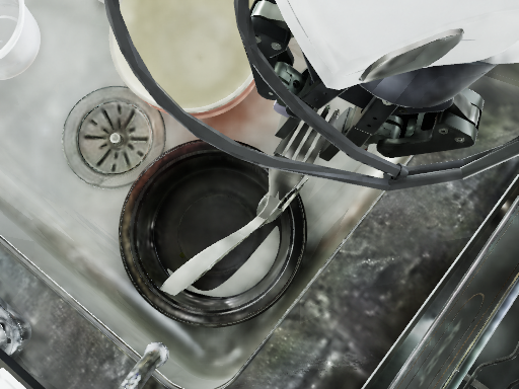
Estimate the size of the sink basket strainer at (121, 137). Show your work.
Physical span ≈ 8.1 cm
Edge pixels: (78, 137), (151, 137)
Span in the image = 151 - 78 = 73 px
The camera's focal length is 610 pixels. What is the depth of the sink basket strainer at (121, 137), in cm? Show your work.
Distance from the camera = focal length · physical span / span in the image = 610 · 8.1 / 73 = 67.7 cm
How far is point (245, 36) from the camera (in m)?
0.22
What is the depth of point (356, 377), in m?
0.47
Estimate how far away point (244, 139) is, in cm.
65.4
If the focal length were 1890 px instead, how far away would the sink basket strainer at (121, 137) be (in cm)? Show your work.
Distance from the camera = focal length · physical span / span in the image = 1890 · 8.1 / 73 = 209.7 cm
